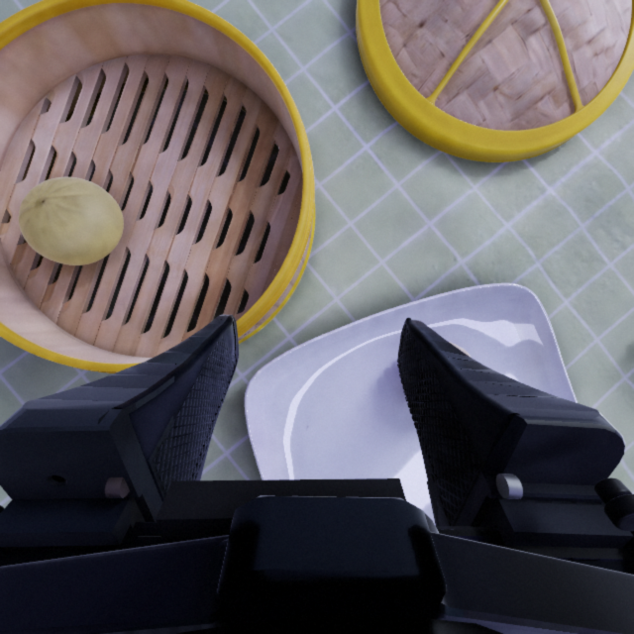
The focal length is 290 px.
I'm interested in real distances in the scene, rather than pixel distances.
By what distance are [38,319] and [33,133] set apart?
0.127 m

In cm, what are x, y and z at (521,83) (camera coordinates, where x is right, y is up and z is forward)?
(14.6, 16.7, 21.0)

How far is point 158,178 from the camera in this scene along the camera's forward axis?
0.202 meters

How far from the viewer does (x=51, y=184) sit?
168 mm

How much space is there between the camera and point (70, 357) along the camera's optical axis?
0.165 m

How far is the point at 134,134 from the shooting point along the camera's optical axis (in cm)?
20.2

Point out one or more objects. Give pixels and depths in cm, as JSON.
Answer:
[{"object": "bamboo steamer basket", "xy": [108, 55], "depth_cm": 19.9}, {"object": "yellow steamed bun", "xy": [55, 223], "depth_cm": 16.4}]

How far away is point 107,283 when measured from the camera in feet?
0.659

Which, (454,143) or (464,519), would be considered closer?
(464,519)

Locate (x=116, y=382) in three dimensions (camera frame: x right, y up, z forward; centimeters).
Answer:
(-4.5, -1.5, 6.5)

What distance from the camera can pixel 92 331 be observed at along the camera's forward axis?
0.201 m

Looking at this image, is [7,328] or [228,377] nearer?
[228,377]

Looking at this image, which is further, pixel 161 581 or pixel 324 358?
pixel 324 358

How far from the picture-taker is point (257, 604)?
26mm

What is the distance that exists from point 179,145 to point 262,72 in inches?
2.86

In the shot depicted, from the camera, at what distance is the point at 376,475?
226 mm

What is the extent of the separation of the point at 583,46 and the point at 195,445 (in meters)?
0.345

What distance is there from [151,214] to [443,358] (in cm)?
20.7
